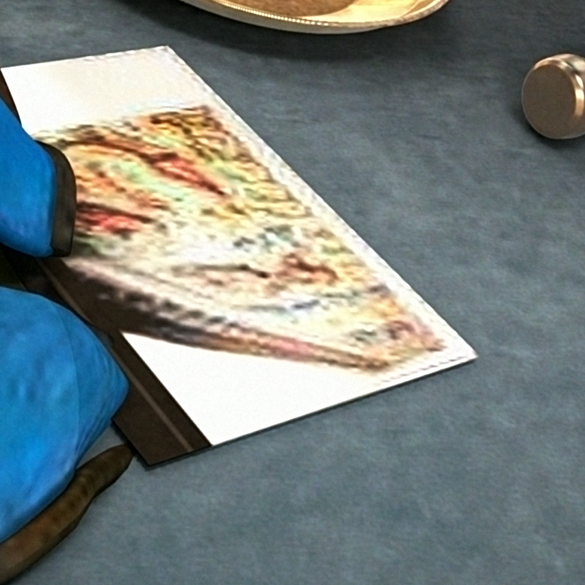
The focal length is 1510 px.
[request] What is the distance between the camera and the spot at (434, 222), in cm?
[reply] ~41.4 cm
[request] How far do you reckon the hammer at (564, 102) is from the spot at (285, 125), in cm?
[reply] ~8.6 cm
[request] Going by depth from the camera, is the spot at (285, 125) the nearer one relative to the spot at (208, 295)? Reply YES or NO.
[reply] NO
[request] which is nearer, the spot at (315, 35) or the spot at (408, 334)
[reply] the spot at (408, 334)
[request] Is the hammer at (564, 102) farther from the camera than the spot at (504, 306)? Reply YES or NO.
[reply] YES
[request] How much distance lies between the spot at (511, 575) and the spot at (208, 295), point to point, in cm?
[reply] ~9.8 cm
